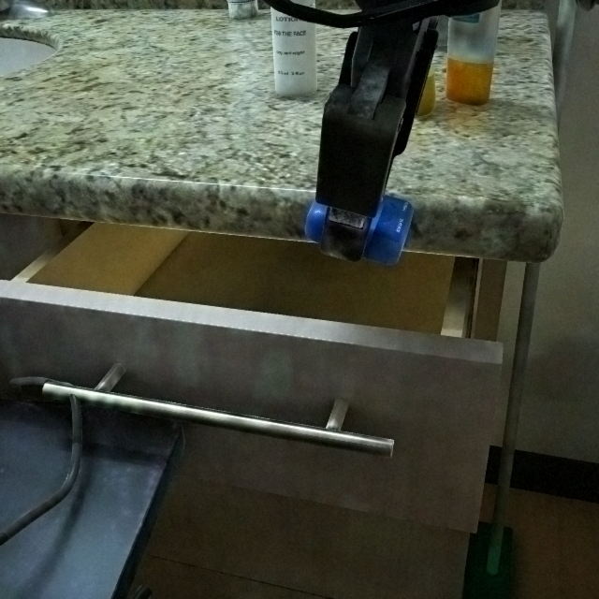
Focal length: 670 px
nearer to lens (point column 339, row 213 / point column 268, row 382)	point column 339, row 213
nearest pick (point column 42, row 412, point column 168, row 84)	point column 42, row 412
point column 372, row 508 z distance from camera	16.5 inches
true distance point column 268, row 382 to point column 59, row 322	5.3 inches
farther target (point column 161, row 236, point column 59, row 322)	point column 161, row 236
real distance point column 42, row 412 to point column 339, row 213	9.6 inches
